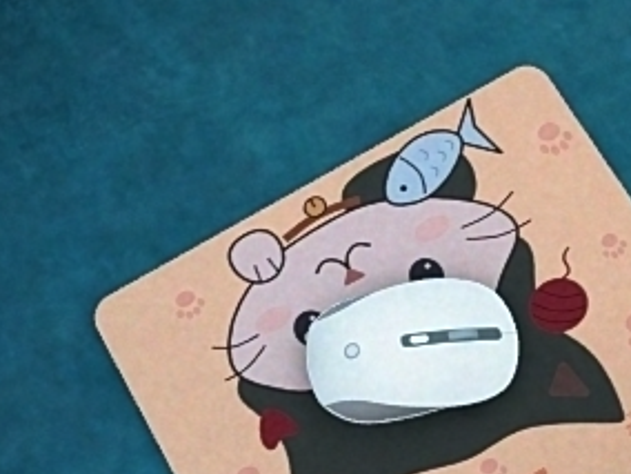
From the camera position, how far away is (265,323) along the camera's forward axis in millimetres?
514

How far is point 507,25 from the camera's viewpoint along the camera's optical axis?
556 mm

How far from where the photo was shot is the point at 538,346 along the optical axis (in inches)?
19.73

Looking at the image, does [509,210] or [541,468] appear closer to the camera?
[541,468]

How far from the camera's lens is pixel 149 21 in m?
0.57

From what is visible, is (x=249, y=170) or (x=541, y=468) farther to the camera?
(x=249, y=170)

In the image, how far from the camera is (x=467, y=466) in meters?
0.49

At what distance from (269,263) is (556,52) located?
0.18m

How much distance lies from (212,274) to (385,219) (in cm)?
8.9

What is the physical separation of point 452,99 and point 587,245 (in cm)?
10.3

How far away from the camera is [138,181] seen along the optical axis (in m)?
0.54

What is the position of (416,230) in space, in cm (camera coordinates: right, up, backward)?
(5.0, 0.3, -52.2)

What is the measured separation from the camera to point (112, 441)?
0.51 meters

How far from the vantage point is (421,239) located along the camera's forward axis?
1.709 feet

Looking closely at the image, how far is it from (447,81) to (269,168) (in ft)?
0.34

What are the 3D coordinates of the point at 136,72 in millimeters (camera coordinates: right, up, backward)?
(-93, 85, -562)
